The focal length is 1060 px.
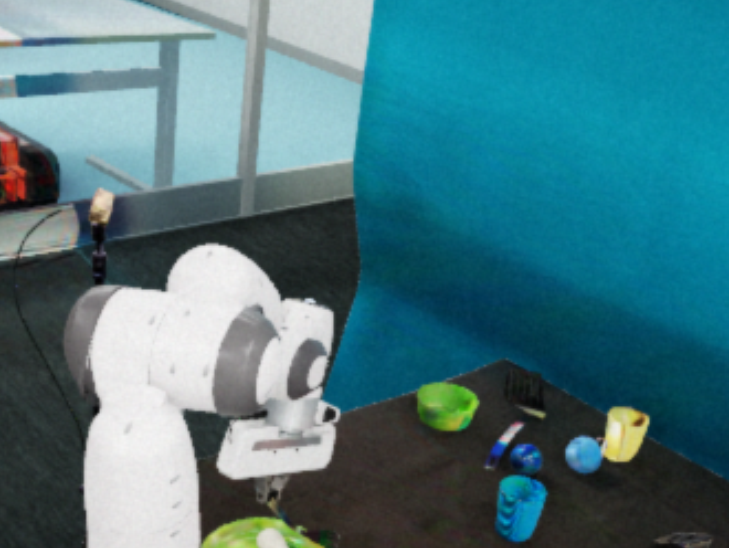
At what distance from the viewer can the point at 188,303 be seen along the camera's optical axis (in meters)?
1.035

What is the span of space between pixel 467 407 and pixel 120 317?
3.677 ft

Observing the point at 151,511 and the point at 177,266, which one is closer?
the point at 151,511

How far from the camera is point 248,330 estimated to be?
1.013 metres

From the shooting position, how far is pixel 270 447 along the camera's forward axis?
150.7 centimetres

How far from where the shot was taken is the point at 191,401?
1.020 meters

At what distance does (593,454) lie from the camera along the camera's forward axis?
1.882 meters

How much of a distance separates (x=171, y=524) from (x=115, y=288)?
0.778 ft

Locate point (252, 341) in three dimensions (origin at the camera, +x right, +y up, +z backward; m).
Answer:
(-0.106, -0.064, -1.006)

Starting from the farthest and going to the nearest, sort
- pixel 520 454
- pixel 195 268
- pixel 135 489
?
pixel 520 454 > pixel 195 268 > pixel 135 489

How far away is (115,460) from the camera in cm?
97.6

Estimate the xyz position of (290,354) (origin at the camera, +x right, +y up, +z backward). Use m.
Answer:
(-0.097, -0.106, -1.397)

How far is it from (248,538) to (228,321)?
2.274 feet

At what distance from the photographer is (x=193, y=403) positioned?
102.3cm

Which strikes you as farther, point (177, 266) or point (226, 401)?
point (177, 266)

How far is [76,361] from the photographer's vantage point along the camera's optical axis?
1.032 m

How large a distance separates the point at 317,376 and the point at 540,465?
0.586 m
